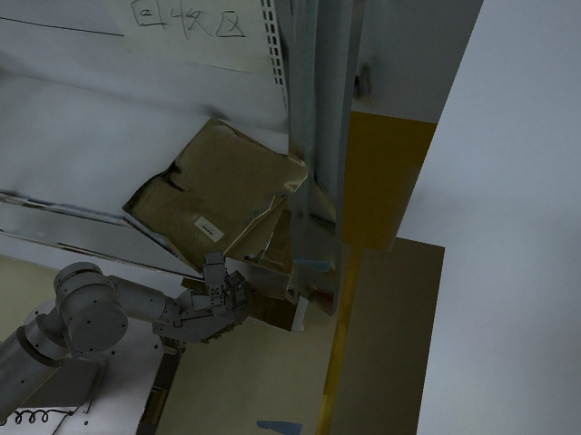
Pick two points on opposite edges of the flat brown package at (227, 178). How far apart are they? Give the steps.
Physical size ≈ 25.6 cm
Opposite edges: (168, 238), (259, 146)
Apparent size = √((259 - 168)² + (238 - 146)²) = 129 px
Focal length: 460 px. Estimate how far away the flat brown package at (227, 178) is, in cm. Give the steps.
Distance = focal length × physical size / apparent size = 460 × 25.6 / 129 = 91.3 cm
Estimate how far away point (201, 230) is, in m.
0.87
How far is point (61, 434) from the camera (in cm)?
143.1
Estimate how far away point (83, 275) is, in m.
0.58
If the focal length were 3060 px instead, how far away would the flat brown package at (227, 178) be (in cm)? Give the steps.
Distance = focal length × physical size / apparent size = 3060 × 25.6 / 129 = 607.3 cm
